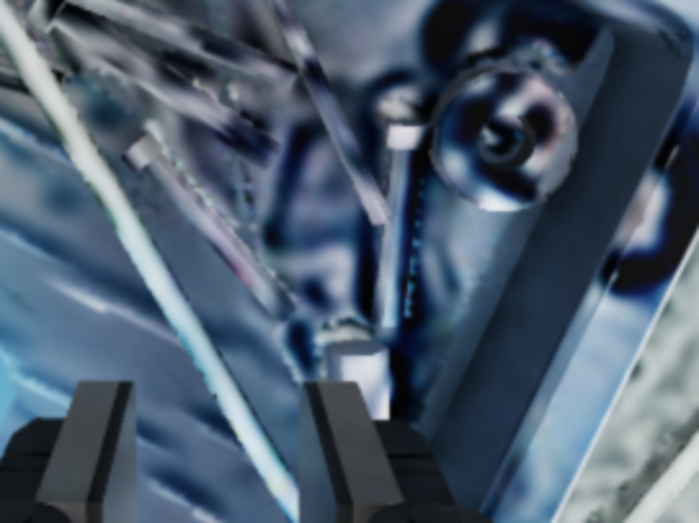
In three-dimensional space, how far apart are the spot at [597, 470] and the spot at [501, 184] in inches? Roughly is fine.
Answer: 4 inches
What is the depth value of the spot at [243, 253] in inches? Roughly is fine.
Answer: 9 inches
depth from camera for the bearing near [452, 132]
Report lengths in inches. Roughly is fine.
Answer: 9 inches
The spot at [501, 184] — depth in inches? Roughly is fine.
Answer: 9 inches
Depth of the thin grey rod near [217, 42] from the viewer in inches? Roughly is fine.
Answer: 8 inches
